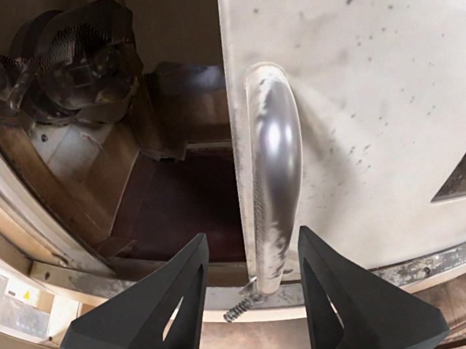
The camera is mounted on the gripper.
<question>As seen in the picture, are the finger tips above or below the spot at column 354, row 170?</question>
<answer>below</answer>
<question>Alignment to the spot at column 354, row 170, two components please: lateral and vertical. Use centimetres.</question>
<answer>right 5.5 cm, up 2.4 cm</answer>
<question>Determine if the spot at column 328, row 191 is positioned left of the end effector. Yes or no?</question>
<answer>no</answer>
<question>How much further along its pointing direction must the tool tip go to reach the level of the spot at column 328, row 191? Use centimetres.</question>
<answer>3.2 cm</answer>
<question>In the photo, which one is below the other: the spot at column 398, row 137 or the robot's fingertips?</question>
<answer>the robot's fingertips</answer>
